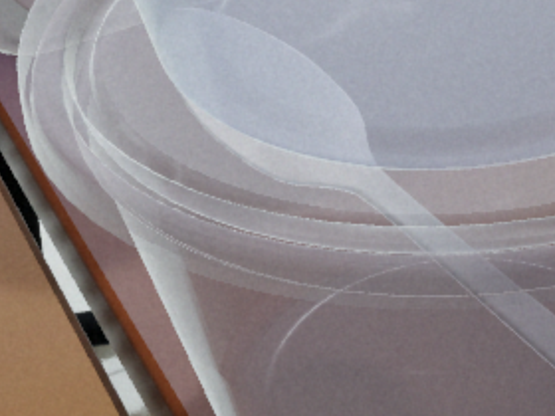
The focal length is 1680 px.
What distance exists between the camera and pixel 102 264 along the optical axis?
30.9 centimetres

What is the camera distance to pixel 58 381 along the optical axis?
286 mm

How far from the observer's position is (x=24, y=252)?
0.317 metres

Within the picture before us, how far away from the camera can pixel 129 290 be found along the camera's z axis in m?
0.302
